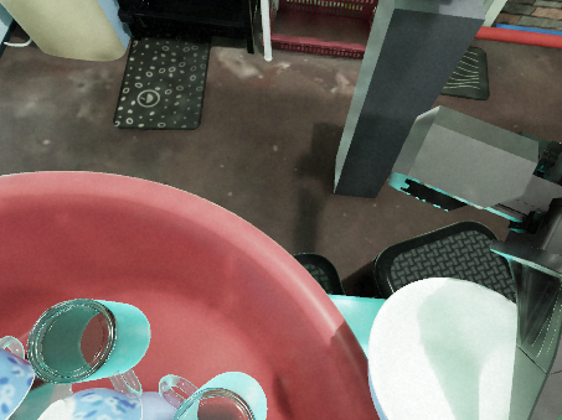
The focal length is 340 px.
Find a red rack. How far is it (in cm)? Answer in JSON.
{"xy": [297, 34], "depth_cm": 135.8}
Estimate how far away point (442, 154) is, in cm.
10.8
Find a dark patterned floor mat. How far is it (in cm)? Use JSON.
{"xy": [163, 102], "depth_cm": 121.3}
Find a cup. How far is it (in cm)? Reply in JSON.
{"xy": [83, 352], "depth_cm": 25.4}
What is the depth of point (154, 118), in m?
1.19
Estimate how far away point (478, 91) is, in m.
1.34
